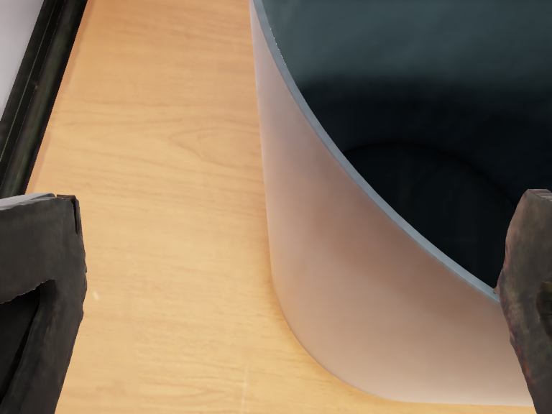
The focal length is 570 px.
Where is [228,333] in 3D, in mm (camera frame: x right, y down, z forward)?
(-32, 86, 387)

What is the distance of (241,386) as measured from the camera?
0.374 meters

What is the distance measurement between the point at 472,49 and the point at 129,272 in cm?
26.7

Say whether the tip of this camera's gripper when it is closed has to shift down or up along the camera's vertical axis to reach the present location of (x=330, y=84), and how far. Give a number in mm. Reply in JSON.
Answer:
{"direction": "up", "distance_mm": 78}

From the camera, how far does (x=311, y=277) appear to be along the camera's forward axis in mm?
209

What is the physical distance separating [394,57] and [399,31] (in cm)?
2.3

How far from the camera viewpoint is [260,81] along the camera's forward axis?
0.505ft

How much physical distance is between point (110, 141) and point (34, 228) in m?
0.386

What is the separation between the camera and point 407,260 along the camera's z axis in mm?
119

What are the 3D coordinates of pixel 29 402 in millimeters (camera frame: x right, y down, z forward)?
(-28, 22, 65)

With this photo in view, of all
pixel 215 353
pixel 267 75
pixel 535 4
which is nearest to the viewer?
pixel 267 75

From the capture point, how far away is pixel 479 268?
40.2 cm

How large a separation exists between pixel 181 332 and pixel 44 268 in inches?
12.92

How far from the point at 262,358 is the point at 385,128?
0.186 meters

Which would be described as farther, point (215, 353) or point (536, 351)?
point (215, 353)

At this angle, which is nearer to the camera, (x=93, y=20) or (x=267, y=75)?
(x=267, y=75)

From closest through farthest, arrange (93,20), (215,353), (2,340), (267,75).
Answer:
(2,340), (267,75), (215,353), (93,20)

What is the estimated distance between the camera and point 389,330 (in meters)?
0.175

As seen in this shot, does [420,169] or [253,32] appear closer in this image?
[253,32]

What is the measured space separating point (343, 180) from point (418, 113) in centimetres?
30.4

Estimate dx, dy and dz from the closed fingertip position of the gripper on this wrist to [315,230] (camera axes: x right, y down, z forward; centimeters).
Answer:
(0.9, 0.0, 8.0)

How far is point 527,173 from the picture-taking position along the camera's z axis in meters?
0.392

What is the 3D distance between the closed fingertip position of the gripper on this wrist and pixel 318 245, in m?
0.089

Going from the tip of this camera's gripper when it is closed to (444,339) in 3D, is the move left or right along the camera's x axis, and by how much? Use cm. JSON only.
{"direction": "right", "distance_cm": 4.1}

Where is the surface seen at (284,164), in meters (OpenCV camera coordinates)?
(0.002, -0.012, 0.159)

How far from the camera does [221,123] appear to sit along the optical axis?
1.464 ft

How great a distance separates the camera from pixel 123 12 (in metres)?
0.482
